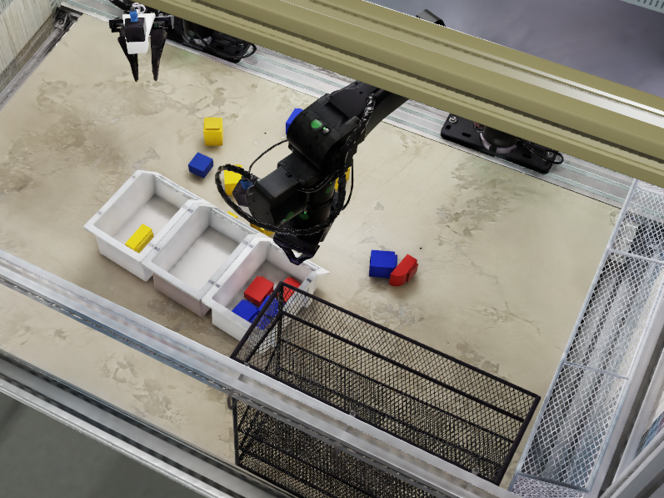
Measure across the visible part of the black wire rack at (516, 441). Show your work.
True size ≈ 32.8 cm
Edges: (256, 316), (520, 441)
Apparent size = √((520 − 256)² + (441 − 316)²) = 292 px
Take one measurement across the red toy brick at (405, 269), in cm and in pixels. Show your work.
True size ≈ 5.7 cm
Edges: (392, 286), (415, 258)
Apparent size = √((415 − 392)² + (286 − 258)²) = 36 px
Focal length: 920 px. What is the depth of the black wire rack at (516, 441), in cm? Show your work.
Distance = focal length × true size ÷ apparent size = 920 × 32.8 ÷ 292 = 103.3 cm
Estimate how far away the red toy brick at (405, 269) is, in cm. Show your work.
Distance = focal length × true size ÷ apparent size = 920 × 5.7 ÷ 36 = 145.7 cm
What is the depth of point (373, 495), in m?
1.122
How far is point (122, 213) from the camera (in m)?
1.558
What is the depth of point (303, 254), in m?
1.364
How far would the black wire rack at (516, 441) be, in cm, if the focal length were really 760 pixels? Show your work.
Distance = focal length × true size ÷ apparent size = 760 × 32.8 ÷ 292 = 85.4 cm
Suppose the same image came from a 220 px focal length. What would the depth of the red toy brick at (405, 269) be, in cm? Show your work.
Distance = focal length × true size ÷ apparent size = 220 × 5.7 ÷ 36 = 34.8 cm
